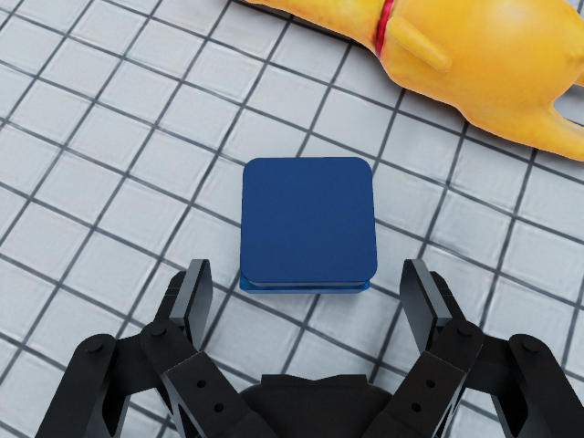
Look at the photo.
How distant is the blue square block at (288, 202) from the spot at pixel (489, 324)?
137 millimetres

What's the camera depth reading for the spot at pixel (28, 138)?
251 millimetres

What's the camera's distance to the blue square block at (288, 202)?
182 millimetres

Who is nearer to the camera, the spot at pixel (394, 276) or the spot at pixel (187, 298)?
the spot at pixel (187, 298)

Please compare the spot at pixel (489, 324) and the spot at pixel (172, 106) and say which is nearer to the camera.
the spot at pixel (489, 324)

